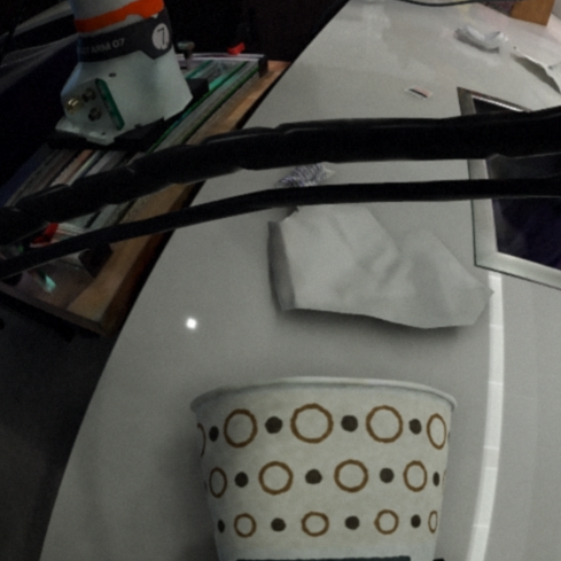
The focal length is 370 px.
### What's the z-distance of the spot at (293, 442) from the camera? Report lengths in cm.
11.3 cm

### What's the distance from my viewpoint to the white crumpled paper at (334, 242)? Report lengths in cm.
22.1 cm

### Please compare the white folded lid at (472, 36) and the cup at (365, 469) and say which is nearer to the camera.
the cup

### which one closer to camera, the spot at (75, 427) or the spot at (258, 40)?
the spot at (75, 427)

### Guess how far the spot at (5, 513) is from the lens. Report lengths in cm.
82.1 cm

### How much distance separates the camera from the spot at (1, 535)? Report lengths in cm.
77.3 cm

